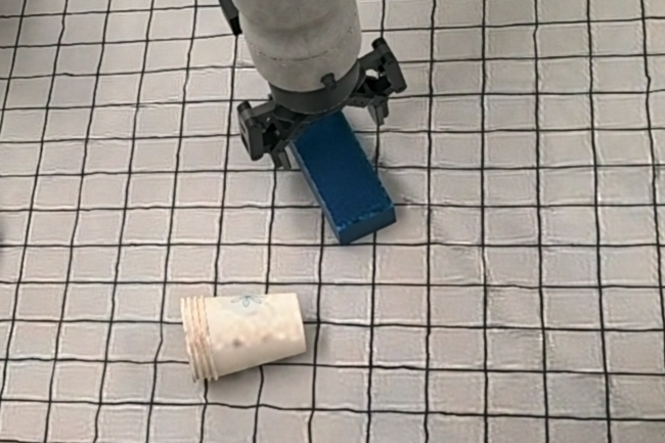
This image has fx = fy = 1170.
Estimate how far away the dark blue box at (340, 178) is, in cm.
111.5
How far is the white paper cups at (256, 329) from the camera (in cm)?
97.5
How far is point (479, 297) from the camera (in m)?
0.998
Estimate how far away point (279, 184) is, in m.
1.085
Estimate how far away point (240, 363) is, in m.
0.978
